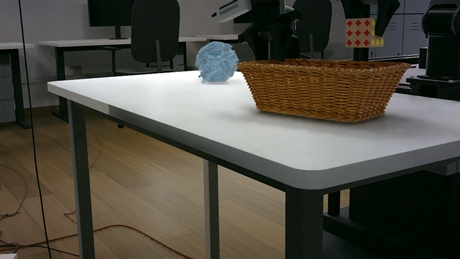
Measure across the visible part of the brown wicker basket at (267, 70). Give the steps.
Real size ≈ 26.8 cm
Opposite edges: (248, 87), (393, 92)
Size in the image = √((393 - 248)² + (92 - 87)²) = 145 px
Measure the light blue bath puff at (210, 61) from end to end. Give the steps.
Real size ≈ 12.6 cm
Opposite edges: (195, 63), (238, 60)
Size in the image = √((238 - 195)² + (63 - 60)²) = 43 px
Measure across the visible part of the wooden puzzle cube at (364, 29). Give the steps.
Real size ≈ 5.6 cm
Opposite edges: (364, 17), (364, 47)
Size in the image = 47 - 17 = 30 px
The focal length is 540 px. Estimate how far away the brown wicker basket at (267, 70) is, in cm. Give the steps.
Distance = focal length × real size / size in the image = 540 × 26.8 / 145 = 99.8 cm
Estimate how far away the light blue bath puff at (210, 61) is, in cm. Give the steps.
Distance = focal length × real size / size in the image = 540 × 12.6 / 43 = 158.2 cm
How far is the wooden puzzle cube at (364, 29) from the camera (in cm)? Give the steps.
Distance = focal length × real size / size in the image = 540 × 5.6 / 30 = 100.8 cm
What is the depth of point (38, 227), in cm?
249.7
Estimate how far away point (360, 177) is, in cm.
69.7
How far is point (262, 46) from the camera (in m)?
1.167
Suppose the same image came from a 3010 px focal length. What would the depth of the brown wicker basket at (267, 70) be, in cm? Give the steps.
Distance = focal length × real size / size in the image = 3010 × 26.8 / 145 = 556.3 cm
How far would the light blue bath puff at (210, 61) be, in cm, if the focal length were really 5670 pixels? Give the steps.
Distance = focal length × real size / size in the image = 5670 × 12.6 / 43 = 1661.4 cm
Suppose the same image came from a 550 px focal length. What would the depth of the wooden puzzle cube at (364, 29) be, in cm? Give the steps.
Distance = focal length × real size / size in the image = 550 × 5.6 / 30 = 102.7 cm
